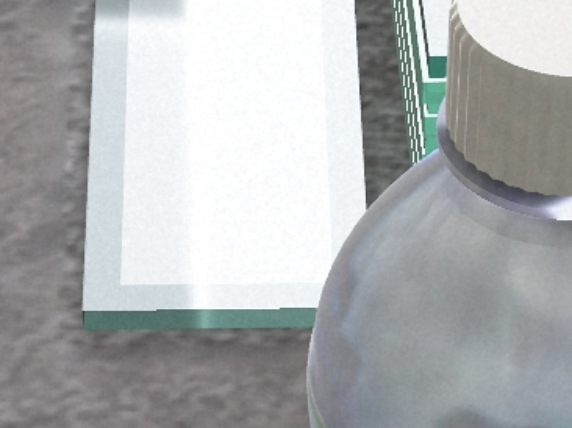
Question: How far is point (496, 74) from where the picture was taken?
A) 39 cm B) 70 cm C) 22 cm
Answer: A)

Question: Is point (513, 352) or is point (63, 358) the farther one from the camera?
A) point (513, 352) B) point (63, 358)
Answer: B)

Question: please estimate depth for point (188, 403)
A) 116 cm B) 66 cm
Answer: B)

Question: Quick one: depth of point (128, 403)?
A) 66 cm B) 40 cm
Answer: A)

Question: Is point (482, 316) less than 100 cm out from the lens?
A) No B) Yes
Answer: B)

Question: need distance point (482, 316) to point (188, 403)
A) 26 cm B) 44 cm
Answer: A)

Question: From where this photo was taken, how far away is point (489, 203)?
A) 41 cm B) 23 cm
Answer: A)

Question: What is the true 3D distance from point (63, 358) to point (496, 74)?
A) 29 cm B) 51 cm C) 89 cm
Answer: A)

